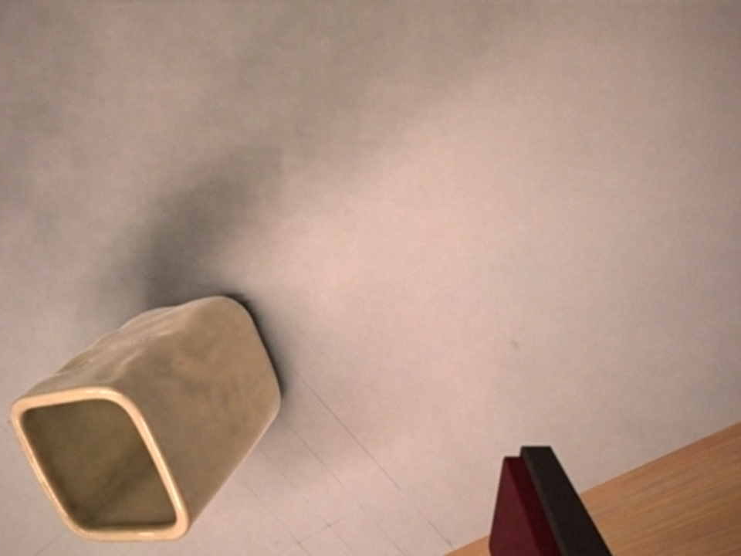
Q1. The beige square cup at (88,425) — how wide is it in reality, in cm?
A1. Looks like 13 cm.

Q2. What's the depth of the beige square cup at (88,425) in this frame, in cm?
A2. I'd say 34 cm.

